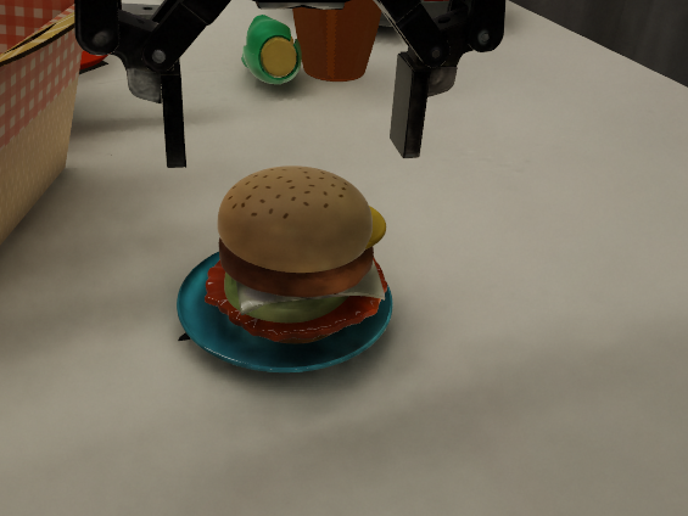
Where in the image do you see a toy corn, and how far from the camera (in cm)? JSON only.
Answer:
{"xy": [280, 57], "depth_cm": 55.5}

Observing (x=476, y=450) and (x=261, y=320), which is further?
(x=261, y=320)

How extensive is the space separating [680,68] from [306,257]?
2.009 meters

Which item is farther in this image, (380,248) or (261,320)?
(380,248)

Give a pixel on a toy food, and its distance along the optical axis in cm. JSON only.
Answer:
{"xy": [335, 318], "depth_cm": 31.2}

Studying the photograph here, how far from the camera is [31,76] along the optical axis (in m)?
0.361

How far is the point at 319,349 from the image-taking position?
32.5cm

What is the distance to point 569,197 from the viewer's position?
0.457m

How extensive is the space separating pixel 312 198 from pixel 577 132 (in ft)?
1.023

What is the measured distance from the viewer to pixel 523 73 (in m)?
0.639

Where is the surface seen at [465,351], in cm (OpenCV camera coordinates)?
(5.5, 4.2, 33.3)

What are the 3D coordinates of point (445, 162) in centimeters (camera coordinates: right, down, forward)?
(6.7, -6.3, 48.8)

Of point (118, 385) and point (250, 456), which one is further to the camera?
point (118, 385)

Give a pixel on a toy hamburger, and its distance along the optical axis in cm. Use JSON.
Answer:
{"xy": [269, 234], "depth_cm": 28.9}

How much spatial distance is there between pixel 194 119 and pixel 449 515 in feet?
1.160

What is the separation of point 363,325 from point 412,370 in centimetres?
3.2

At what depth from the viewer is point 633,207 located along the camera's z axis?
451 millimetres

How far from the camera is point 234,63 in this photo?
621 mm

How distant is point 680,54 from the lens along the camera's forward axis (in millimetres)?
1970

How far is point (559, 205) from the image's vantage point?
44.8cm
